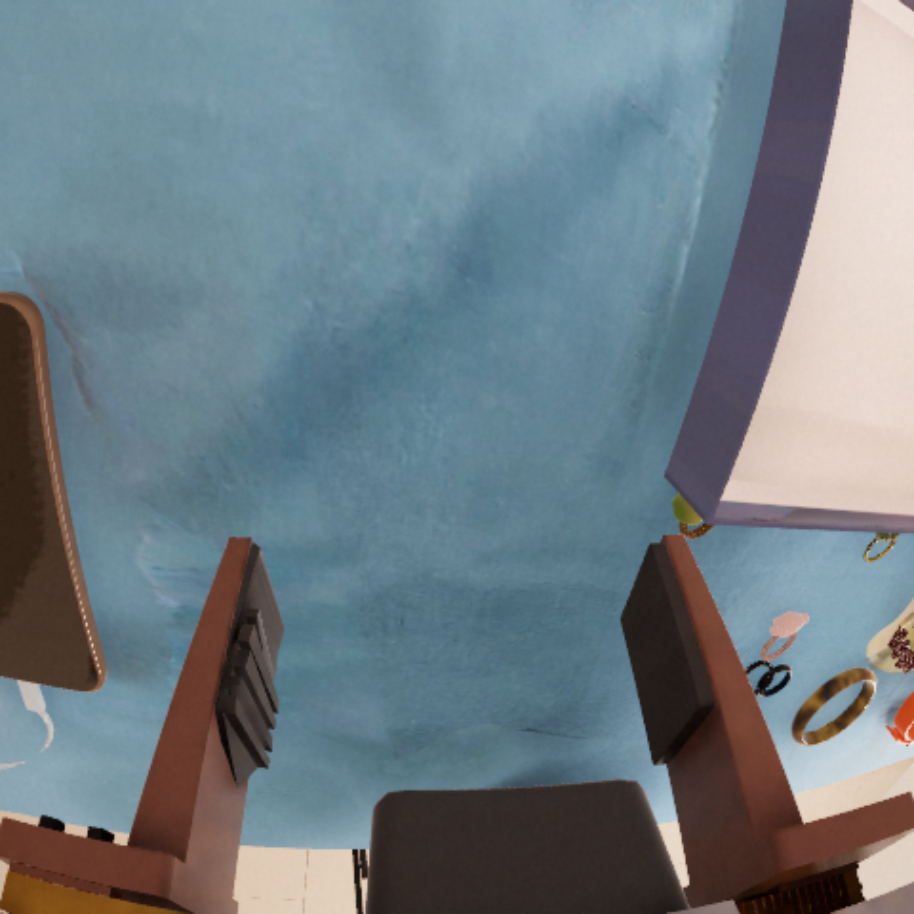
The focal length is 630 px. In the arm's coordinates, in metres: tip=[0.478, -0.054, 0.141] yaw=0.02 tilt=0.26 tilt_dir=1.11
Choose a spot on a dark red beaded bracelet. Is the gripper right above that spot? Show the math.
Dark red beaded bracelet: at (907, 665)
Spot straight below the gripper: (414, 428)
Offset right in the picture ≈ 0.319 m
Offset up in the picture ≈ -0.181 m
Picture right, in the arm's axes = (cos(yaw), sin(yaw)) = (cos(0.02), sin(0.02)) = (1.000, 0.020)
Picture up, in the arm's axes = (-sin(yaw), cos(yaw)) = (-0.020, 1.000)
Move = offset right × picture right + offset up × picture up = 0.319 × (1.000, 0.020) + (-0.181) × (-0.020, 1.000) = (0.323, -0.175) m
Goal = tip + move = (0.478, -0.054) + (0.323, -0.175) = (0.801, -0.229) m
Length of the move = √(0.323² + (-0.175)²) = 0.367 m
Lined up (within 0.02 m)? 0.367 ≥ 0.02, so no
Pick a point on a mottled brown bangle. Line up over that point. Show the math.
Mottled brown bangle: at (855, 709)
Spot straight below the gripper: (414, 428)
Offset right in the picture ≈ 0.280 m
Offset up in the picture ≈ -0.206 m
Picture right, in the arm's axes = (cos(yaw), sin(yaw)) = (cos(0.02), sin(0.02)) = (1.000, 0.020)
Picture up, in the arm's axes = (-sin(yaw), cos(yaw)) = (-0.020, 1.000)
Move = offset right × picture right + offset up × picture up = 0.280 × (1.000, 0.020) + (-0.206) × (-0.020, 1.000) = (0.284, -0.200) m
Goal = tip + move = (0.478, -0.054) + (0.284, -0.200) = (0.762, -0.254) m
Length of the move = √(0.284² + (-0.200)²) = 0.347 m
Lined up before moving (within 0.02 m)? 0.347 ≥ 0.02, so no
